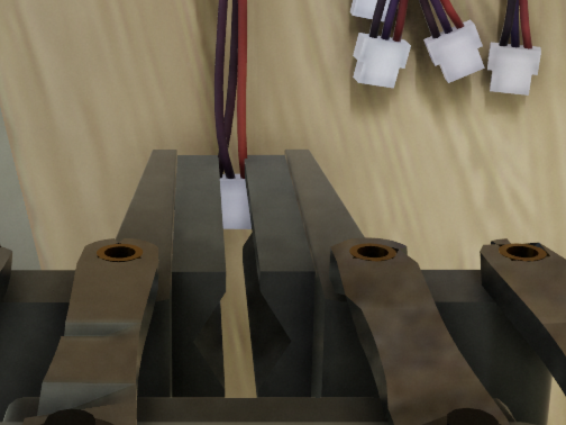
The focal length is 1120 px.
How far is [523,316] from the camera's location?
13.3 centimetres

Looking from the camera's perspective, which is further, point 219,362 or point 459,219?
point 459,219

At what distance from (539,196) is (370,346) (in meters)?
0.13

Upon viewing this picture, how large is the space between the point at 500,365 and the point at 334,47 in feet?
0.34

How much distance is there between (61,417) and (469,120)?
0.16m

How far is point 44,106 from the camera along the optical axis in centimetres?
23.3

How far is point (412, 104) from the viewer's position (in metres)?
0.24

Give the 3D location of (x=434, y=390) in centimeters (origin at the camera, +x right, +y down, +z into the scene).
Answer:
(1.5, 1.8, 11.3)

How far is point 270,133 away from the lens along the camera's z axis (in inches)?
9.40

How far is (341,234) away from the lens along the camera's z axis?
0.17 metres

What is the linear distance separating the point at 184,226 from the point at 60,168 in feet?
0.25

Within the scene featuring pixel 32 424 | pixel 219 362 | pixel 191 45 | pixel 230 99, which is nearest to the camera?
pixel 32 424

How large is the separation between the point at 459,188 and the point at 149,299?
12.6 centimetres

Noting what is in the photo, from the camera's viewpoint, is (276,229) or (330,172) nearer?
(276,229)

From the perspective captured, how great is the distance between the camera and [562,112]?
24.2cm

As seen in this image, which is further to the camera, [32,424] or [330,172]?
[330,172]

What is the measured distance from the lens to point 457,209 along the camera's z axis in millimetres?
248

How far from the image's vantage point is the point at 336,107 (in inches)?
9.37

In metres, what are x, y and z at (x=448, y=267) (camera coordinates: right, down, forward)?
(0.036, 0.012, 0.252)

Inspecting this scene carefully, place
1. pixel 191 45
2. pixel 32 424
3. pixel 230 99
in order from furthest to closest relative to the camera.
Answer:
1. pixel 191 45
2. pixel 230 99
3. pixel 32 424

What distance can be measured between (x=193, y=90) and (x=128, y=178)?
24 millimetres

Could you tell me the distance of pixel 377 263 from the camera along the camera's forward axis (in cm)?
14.3

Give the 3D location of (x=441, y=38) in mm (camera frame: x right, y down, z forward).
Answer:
(32, -35, 226)
